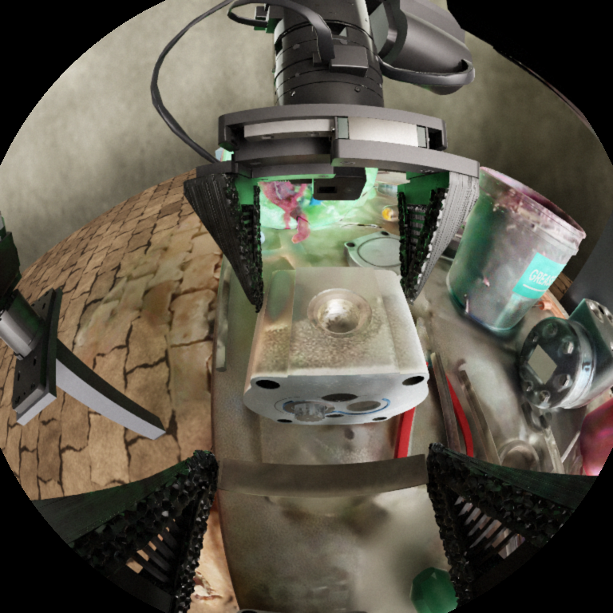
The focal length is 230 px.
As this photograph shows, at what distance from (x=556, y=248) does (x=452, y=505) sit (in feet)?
0.659

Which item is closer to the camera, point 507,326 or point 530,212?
point 530,212

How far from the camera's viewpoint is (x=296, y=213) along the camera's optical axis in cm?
27.8

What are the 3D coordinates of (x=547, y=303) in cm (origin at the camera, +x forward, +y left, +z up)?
(21.0, -35.6, 0.4)

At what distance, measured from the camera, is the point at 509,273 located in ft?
0.491

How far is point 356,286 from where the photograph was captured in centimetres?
11.8

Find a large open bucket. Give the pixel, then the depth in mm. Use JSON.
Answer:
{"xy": [492, 267], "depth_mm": 164}

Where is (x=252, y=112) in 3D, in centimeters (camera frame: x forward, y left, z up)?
(6.9, 2.2, 7.8)

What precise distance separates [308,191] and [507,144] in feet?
5.348

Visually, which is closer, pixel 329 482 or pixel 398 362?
pixel 329 482

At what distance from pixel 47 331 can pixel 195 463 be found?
0.991ft

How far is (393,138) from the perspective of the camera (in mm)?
71

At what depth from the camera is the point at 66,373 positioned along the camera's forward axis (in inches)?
7.41

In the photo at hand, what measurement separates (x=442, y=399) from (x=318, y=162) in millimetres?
182

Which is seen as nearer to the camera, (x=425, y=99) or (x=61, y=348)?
(x=61, y=348)

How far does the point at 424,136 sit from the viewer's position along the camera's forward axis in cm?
7.0

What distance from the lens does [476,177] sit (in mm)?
74

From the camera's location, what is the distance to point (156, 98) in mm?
85
